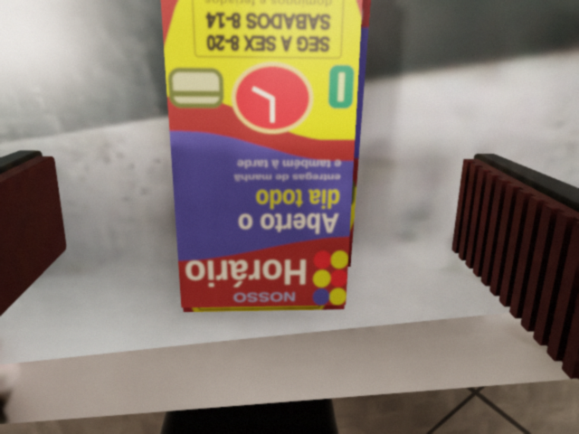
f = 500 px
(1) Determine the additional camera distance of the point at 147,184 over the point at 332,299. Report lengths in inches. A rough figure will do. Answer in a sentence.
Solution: The range offset of the point at 147,184 beyond the point at 332,299 is 1 inch.
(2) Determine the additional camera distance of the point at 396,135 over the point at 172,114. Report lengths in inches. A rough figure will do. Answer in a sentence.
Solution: The range offset of the point at 396,135 beyond the point at 172,114 is 2 inches.
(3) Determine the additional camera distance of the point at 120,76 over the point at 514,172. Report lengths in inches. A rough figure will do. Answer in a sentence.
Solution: The range offset of the point at 120,76 beyond the point at 514,172 is 3 inches.
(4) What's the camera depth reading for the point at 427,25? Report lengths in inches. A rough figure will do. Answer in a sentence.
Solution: The distance between the lens and the point at 427,25 is 7 inches.
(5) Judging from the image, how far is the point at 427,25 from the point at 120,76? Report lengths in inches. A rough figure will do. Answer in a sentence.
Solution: The distance separating the point at 427,25 and the point at 120,76 is roughly 4 inches.
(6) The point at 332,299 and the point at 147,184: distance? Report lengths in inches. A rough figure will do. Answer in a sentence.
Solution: In the real scene, the point at 332,299 and the point at 147,184 are separated by 3 inches, point to point.
